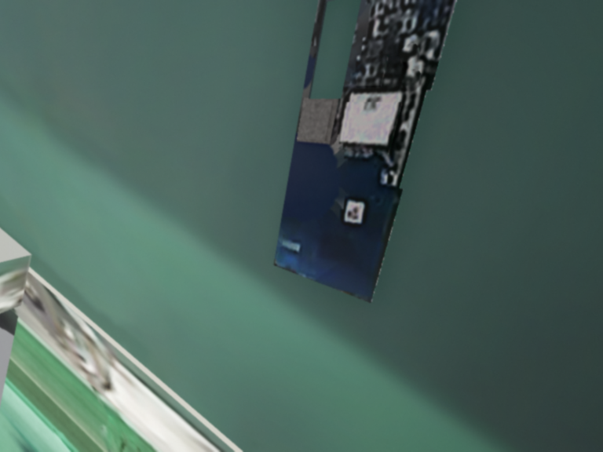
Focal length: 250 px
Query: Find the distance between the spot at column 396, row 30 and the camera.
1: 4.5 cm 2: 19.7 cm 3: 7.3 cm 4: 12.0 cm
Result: 3: 7.3 cm
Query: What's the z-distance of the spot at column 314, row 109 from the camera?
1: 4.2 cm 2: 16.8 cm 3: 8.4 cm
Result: 3: 8.4 cm
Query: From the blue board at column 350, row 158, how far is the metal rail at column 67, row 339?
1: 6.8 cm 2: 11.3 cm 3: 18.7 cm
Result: 3: 18.7 cm
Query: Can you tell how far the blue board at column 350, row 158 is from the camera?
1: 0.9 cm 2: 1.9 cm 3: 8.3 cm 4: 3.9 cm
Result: 3: 8.3 cm
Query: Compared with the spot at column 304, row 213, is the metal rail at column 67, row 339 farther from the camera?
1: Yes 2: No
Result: 1: Yes
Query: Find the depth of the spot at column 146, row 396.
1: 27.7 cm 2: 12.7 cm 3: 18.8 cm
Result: 2: 12.7 cm
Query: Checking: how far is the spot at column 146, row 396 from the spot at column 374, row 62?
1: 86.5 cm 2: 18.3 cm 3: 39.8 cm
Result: 2: 18.3 cm
